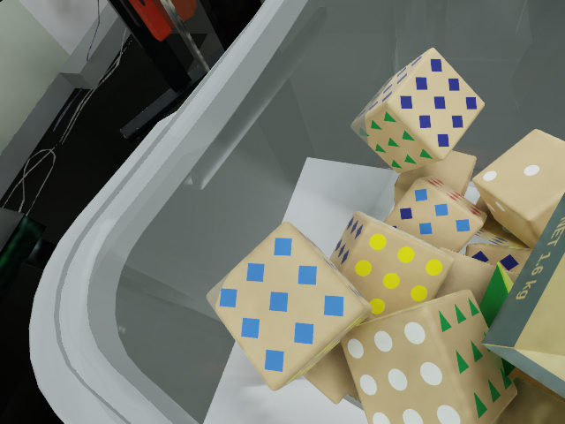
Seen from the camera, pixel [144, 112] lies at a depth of one hundred forty-six centimetres.
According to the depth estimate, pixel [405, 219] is twenty-nine centimetres from the camera.
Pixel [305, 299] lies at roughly seventeen centimetres from the camera.
